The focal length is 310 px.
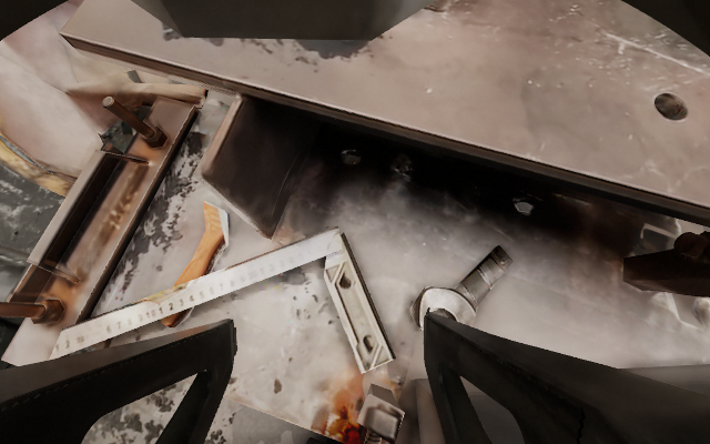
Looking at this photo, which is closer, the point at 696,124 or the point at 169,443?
the point at 169,443

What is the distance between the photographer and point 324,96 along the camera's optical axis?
190 millimetres

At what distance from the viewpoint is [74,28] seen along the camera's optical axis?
0.208 m

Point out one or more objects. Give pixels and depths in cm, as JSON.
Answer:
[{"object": "clamp bar", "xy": [140, 159], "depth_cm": 35.5}, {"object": "try square", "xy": [351, 286], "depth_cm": 30.9}]

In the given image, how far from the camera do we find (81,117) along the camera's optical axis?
1.273ft

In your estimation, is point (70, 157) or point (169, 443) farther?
point (70, 157)

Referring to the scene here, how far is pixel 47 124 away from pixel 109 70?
0.118 m

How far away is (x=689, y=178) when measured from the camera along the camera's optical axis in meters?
0.172

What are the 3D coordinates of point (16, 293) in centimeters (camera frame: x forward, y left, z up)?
(29.0, 32.0, -6.7)

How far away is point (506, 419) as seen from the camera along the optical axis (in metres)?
0.196

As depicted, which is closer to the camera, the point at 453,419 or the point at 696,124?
the point at 453,419

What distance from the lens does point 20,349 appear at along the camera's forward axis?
0.965 feet

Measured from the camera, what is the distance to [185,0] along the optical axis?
0.024 metres

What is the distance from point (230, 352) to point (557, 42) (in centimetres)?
25.7

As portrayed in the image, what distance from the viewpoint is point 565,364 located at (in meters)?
0.050

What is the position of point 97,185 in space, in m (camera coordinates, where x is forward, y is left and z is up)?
(0.339, 0.284, 0.040)

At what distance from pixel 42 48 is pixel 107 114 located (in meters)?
0.113

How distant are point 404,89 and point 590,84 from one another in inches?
4.58
